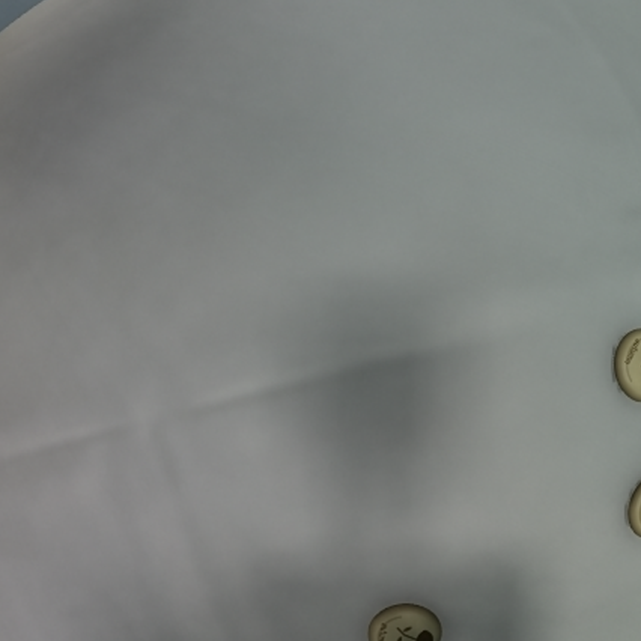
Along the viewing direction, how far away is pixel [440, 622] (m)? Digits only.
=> 0.101
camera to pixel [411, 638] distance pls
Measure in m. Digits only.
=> 0.099
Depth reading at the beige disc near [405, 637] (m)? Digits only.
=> 0.099
